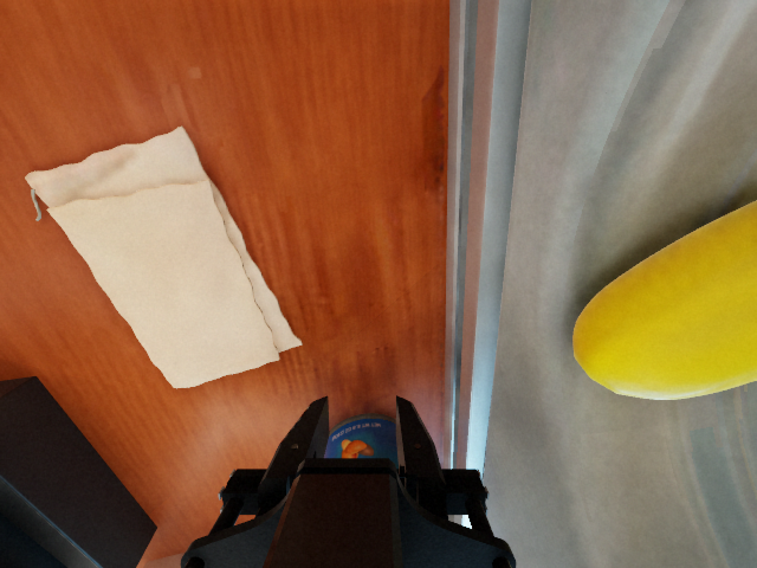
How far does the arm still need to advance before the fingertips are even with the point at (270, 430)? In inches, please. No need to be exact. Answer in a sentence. The fingertips would draw even with the point at (270, 430) after a forward move of 1 inch.
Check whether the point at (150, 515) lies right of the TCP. No.
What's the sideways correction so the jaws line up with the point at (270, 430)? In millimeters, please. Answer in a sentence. To be in line with the point at (270, 430), the fingertips should slide 68 millimeters to the left.
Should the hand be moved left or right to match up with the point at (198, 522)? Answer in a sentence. In the photo, the point at (198, 522) is found to the left of the gripper.
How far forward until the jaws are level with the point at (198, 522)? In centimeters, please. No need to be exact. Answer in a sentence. Depth-wise, along the approach, the point at (198, 522) lies in front of the fingers by 4 centimeters.
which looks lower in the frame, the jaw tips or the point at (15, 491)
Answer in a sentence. The point at (15, 491) is lower in the frame.
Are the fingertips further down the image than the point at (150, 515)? No.
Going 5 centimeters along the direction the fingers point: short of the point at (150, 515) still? No.
